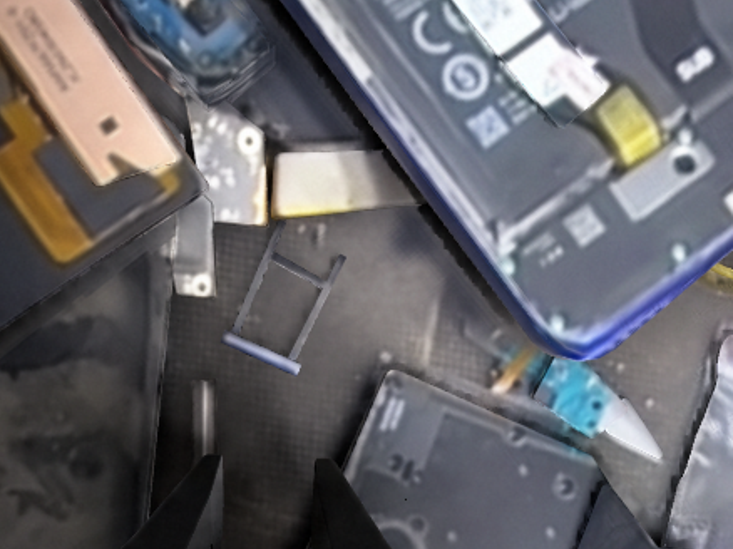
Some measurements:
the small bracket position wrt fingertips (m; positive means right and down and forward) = -0.015, -0.035, +0.028
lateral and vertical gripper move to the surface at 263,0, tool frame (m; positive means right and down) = -0.002, -0.073
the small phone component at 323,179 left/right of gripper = right
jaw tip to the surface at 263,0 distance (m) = 0.094
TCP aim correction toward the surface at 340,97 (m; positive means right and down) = +0.014, -0.056
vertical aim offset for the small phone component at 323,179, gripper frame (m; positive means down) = -0.043
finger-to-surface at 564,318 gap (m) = 0.057
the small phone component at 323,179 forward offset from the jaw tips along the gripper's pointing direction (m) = 0.035
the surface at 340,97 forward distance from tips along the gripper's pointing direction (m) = 0.049
